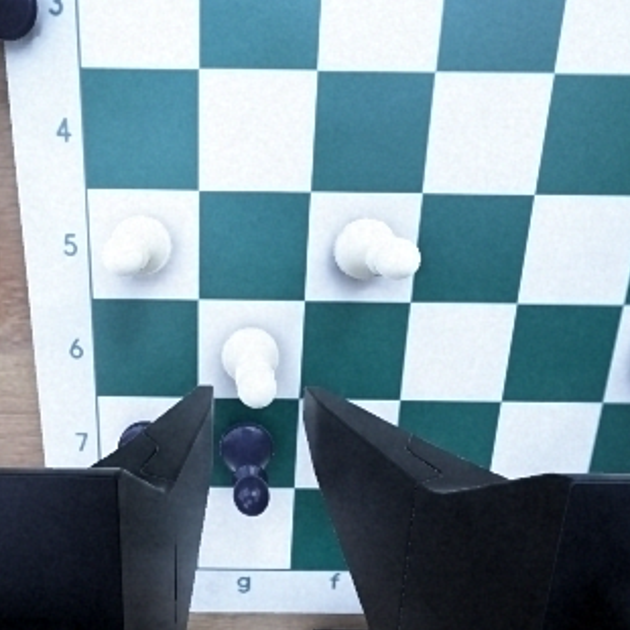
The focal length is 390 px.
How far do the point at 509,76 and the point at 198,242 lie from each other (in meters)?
0.115

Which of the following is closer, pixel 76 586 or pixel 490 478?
pixel 76 586

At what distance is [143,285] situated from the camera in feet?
0.420

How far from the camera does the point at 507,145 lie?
0.148 metres

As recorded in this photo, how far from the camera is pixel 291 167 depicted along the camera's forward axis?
0.131m

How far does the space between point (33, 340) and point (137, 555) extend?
0.399 ft

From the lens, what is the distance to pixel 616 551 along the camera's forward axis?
46 millimetres

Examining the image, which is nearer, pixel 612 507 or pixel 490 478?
pixel 612 507

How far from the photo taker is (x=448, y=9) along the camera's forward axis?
0.130 metres

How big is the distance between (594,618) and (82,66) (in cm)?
15.7

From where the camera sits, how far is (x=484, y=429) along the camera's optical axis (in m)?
0.180

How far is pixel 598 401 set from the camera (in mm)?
188

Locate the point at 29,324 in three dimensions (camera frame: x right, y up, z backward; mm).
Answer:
(-109, -2, -122)

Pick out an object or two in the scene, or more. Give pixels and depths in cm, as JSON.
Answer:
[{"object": "white pawn", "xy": [248, 346], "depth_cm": 13.4}]

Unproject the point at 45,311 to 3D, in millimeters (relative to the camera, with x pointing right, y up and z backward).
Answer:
(-101, 2, -121)

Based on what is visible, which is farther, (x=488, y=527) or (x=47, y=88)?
(x=47, y=88)

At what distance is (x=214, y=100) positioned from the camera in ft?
0.385
